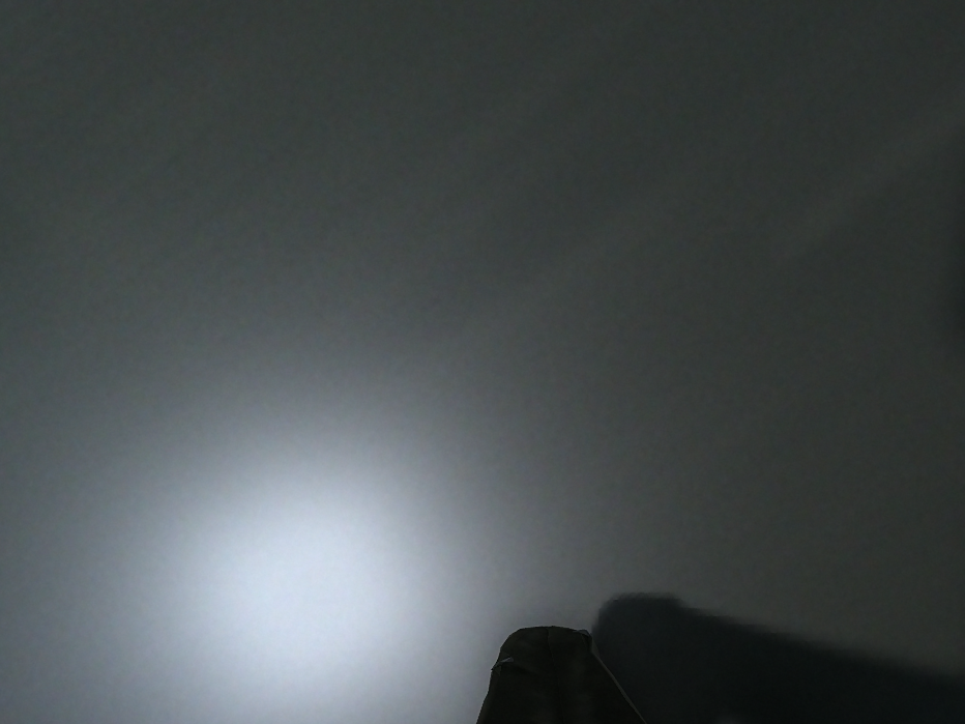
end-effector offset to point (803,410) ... right 31 millimeters / up 16 millimeters / forward 26 millimeters
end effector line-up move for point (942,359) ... right 46 millimeters / up 22 millimeters
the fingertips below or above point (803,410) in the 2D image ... below
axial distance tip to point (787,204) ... 40 millimeters
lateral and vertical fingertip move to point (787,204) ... right 30 millimeters / up 37 millimeters
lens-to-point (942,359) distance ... 109 millimeters
